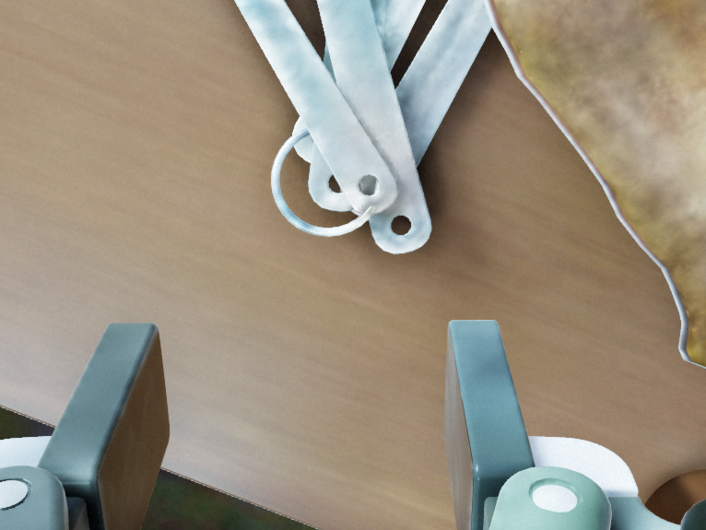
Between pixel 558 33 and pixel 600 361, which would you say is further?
pixel 600 361

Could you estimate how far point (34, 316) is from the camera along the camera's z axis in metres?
0.222

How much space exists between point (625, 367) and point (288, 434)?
80 mm

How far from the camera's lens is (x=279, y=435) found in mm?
228

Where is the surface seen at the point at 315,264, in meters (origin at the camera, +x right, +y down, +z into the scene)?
(-0.008, 0.000, 0.217)

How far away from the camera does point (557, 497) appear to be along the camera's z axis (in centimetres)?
10.1

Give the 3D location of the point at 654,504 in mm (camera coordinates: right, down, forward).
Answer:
(70, 56, 224)

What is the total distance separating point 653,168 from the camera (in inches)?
6.26

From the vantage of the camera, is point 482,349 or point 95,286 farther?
point 95,286

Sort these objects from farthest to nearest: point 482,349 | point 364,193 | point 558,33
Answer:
1. point 364,193
2. point 558,33
3. point 482,349

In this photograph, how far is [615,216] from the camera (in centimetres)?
21.3

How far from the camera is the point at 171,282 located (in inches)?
8.62

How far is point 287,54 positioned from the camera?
0.642ft

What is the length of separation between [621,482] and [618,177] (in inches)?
2.57

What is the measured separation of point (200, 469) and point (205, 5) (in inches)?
4.18

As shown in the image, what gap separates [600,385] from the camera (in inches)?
8.78

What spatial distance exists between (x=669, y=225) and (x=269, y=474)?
0.376 ft

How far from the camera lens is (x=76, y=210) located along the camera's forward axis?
0.215 metres

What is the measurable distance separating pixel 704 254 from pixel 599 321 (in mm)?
55

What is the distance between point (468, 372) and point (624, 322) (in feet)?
0.335

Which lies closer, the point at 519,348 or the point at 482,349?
the point at 482,349

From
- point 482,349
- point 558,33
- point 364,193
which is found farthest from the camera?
point 364,193

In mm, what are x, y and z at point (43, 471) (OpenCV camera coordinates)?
(-34, 23, 106)
